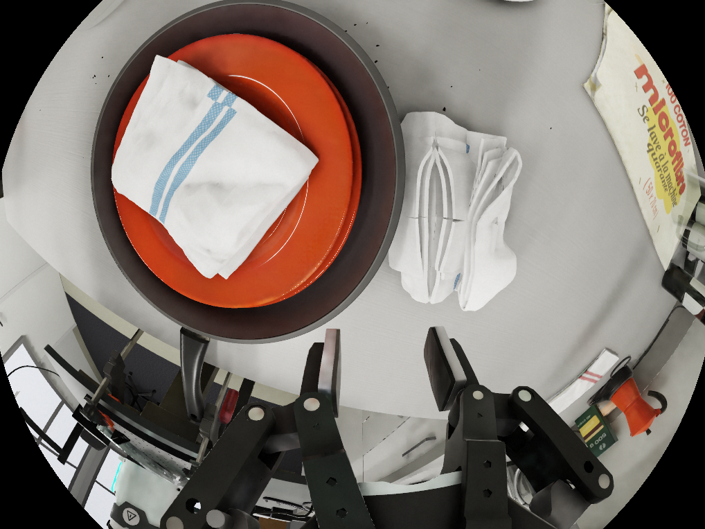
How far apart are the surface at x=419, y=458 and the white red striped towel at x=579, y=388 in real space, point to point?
50 centimetres

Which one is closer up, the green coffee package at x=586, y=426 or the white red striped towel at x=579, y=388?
the white red striped towel

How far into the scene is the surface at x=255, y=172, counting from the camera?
16 centimetres

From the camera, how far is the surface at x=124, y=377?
28 centimetres

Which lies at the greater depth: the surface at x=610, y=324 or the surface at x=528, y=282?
the surface at x=610, y=324

